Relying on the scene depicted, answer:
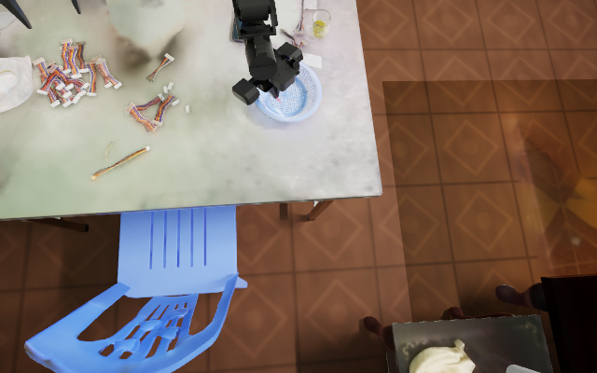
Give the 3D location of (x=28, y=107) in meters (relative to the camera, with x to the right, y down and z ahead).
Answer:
(-0.706, -0.206, 0.883)

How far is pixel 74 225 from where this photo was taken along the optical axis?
145.6cm

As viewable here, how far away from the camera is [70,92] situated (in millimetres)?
890

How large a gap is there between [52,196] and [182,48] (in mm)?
515

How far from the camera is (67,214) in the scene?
83.3 cm

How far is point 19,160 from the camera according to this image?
851mm

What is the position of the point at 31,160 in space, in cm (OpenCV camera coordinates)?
(-67.6, -6.5, 85.3)

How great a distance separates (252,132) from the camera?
92.1 centimetres

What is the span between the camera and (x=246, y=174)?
0.894m

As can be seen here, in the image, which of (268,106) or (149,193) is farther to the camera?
(268,106)

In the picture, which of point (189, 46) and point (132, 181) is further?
point (189, 46)

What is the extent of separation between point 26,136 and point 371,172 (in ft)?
2.968

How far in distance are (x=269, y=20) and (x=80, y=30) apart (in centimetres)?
52.8

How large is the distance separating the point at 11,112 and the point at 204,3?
1.956ft

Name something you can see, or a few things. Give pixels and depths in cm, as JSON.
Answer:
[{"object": "clear glass", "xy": [325, 17], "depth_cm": 97.2}]

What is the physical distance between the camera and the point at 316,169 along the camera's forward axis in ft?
2.998

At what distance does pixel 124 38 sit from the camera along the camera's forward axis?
951 mm
